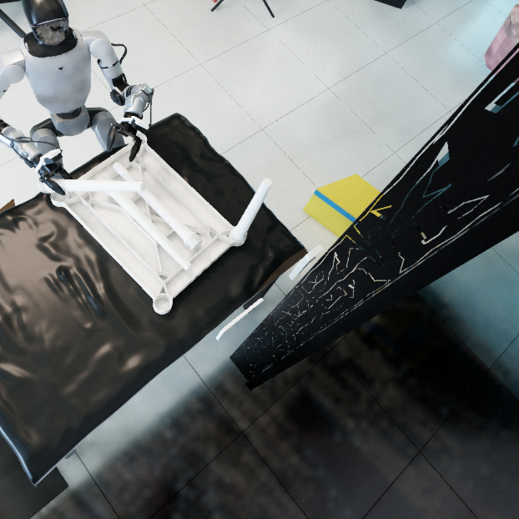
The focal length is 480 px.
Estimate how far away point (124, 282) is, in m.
1.576
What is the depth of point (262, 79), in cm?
305.1
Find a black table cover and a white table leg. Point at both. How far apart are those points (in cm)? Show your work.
Black table cover: pixel (18, 316), depth ≈ 147.6 cm
White table leg: pixel (119, 186), depth ≈ 140.0 cm
Offset in the image plane ≈ 50.8 cm
Depth offset = 147.6 - 140.0 = 7.6 cm
Distance = √(offset in the image plane² + depth offset²) = √(50.8² + 7.6²) = 51.4 cm
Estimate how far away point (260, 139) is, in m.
2.846
